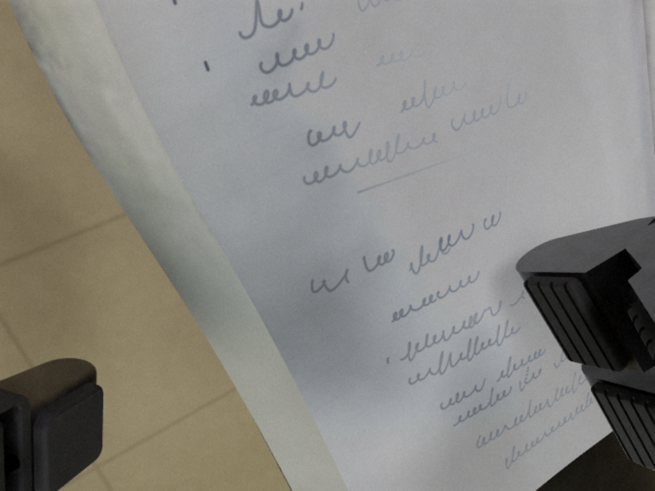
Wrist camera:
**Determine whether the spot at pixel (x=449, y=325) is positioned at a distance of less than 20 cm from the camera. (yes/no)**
yes

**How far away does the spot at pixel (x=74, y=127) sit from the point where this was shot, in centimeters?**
about 10.8 cm

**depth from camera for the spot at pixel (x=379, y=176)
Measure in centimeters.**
about 12.9 cm

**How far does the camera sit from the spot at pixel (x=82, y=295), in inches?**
about 31.0 in

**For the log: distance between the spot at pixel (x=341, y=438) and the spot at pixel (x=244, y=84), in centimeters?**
about 8.7 cm

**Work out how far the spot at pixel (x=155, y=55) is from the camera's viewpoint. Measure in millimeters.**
about 103 mm

